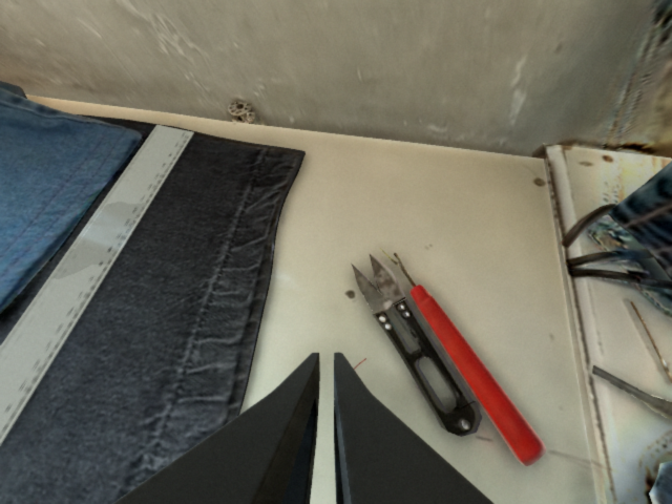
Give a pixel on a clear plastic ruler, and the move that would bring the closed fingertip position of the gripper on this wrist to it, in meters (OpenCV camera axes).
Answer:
[29, 342], offset (-0.171, 0.007, 0.036)

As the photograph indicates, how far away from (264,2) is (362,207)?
0.134 meters

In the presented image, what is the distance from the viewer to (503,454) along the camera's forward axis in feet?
0.341

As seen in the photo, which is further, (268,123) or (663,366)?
(268,123)

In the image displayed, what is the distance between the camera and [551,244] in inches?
5.50

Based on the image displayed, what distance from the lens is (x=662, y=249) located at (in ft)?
0.314

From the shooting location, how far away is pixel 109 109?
18.2cm

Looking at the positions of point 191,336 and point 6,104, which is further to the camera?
point 6,104

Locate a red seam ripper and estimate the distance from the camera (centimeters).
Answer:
(517,424), 9.9 centimeters

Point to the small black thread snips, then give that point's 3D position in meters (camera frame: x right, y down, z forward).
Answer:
(468, 411), at (0.069, 0.082, 0.105)

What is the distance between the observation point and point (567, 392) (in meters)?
0.112

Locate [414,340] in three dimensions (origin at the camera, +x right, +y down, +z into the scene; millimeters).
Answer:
(45, 51, 117)

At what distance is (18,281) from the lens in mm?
125

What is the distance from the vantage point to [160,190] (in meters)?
0.149

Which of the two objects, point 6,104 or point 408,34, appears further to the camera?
point 6,104

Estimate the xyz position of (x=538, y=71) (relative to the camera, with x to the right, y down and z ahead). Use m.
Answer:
(0.128, -0.114, 0.129)

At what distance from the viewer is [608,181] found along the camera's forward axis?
15.5cm

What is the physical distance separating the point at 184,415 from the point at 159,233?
0.111 meters

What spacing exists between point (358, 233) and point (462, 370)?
9.8cm

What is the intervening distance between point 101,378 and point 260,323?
0.088 metres
